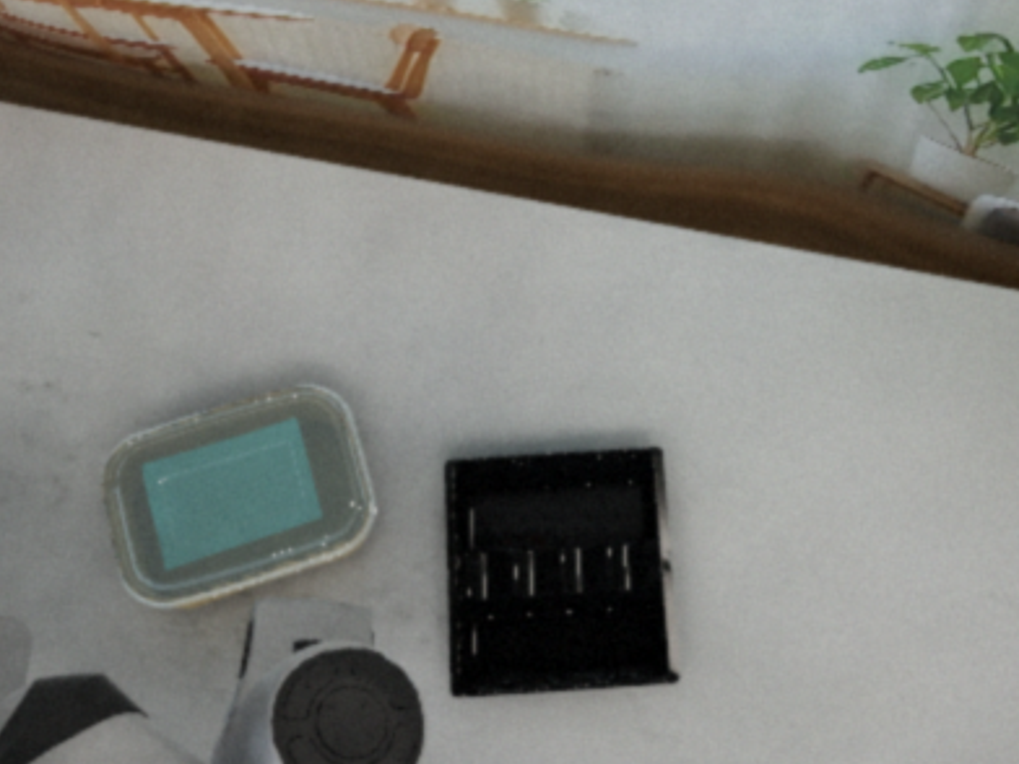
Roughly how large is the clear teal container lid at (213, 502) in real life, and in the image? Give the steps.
Actual span ≈ 16.9 cm
Edges: (111, 532), (366, 459)
Span in pixels = √((366 − 111)² + (532 − 459)²) = 265 px
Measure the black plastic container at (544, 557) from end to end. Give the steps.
Actual span ≈ 15.7 cm
Edges: (551, 452), (565, 691)
Span in pixels = √((565 − 551)² + (691 − 452)²) = 239 px
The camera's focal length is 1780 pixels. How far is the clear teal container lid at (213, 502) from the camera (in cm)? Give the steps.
Depth = focal length × actual span / span in pixels = 1780 × 16.9 / 265 = 113.5 cm
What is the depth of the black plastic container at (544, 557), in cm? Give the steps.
Depth = focal length × actual span / span in pixels = 1780 × 15.7 / 239 = 116.9 cm
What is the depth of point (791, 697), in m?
1.17
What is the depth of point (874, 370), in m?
1.25
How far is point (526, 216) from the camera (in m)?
1.30
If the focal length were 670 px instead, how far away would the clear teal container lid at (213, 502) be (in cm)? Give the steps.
Depth = focal length × actual span / span in pixels = 670 × 16.9 / 265 = 42.7 cm
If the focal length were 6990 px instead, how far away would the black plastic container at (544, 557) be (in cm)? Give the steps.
Depth = focal length × actual span / span in pixels = 6990 × 15.7 / 239 = 459.2 cm
